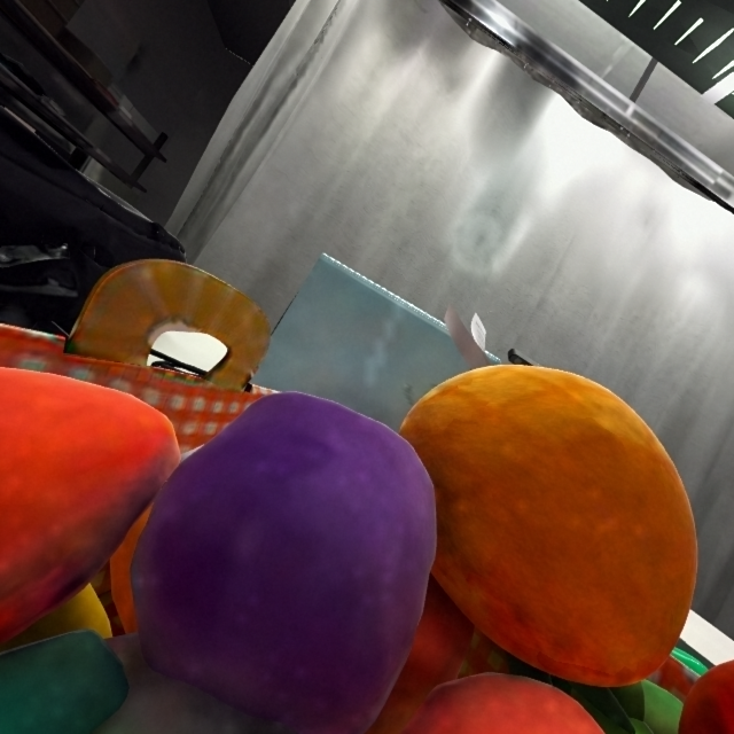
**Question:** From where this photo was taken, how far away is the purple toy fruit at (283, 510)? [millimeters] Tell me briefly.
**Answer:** 47mm or so.

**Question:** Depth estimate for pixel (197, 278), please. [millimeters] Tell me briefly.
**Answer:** The depth is 109mm.

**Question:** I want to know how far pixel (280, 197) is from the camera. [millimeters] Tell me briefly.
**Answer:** It's about 1176mm away.

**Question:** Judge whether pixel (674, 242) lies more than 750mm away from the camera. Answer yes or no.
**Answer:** Yes.

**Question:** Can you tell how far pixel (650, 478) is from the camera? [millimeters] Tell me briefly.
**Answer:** Around 71mm.

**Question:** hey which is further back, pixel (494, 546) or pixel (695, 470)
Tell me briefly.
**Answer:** The more distant is pixel (695, 470).

